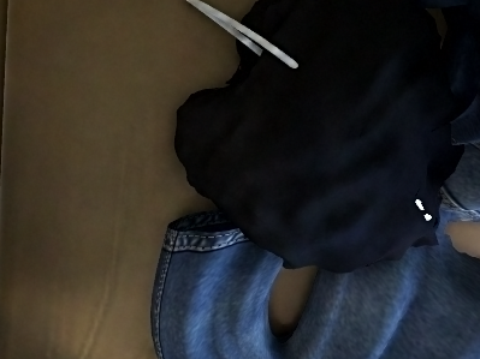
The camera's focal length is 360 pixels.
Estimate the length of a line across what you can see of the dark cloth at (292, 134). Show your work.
Actual span ≈ 17.5 cm
Endpoints: (183, 164), (452, 92)
Span in pixels = √((452 - 183)² + (164 - 92)²) = 278 px
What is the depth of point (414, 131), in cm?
21.6
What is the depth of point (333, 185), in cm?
20.4
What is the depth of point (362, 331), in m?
0.257
